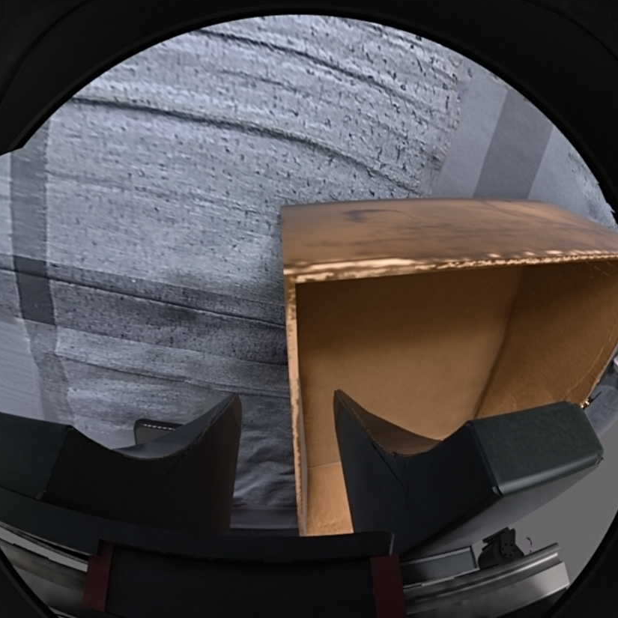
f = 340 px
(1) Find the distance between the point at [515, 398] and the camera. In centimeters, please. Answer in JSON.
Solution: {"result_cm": 28}
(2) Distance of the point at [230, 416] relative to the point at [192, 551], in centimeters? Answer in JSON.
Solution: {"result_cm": 10}
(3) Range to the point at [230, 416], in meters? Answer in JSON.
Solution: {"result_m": 0.12}
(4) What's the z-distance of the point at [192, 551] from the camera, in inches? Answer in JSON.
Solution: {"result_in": 1}
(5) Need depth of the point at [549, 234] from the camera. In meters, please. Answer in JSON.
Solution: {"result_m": 0.14}
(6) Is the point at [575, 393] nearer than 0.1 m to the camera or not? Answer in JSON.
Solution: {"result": false}
